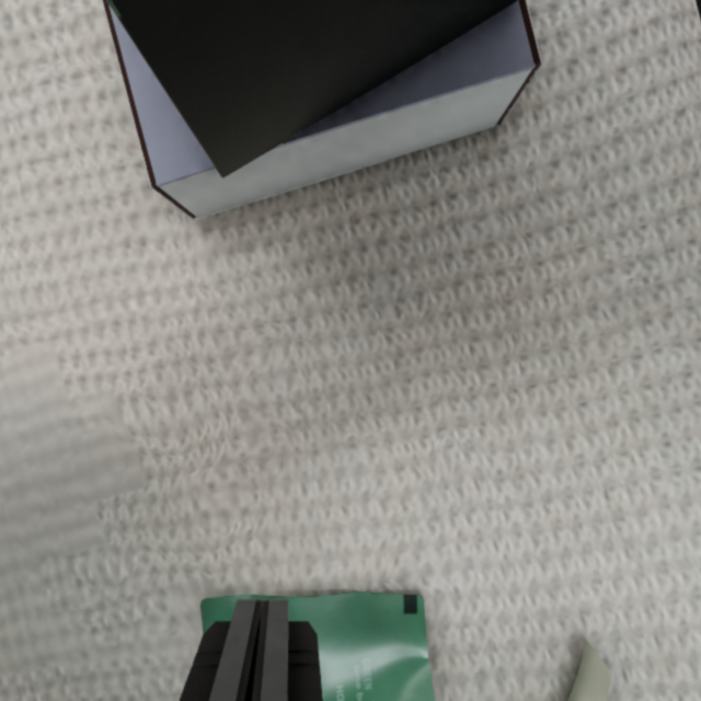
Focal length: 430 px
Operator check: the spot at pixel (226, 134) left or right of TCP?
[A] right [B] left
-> [B]
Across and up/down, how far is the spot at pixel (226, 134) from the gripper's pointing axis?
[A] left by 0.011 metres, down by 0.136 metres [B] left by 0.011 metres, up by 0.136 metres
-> [B]
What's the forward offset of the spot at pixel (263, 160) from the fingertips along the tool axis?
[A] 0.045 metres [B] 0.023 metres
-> [A]
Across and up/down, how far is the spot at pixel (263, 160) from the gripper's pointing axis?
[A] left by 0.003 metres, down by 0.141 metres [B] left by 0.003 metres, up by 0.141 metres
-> [B]
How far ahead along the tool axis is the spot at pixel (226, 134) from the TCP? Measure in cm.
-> 1.4 centimetres
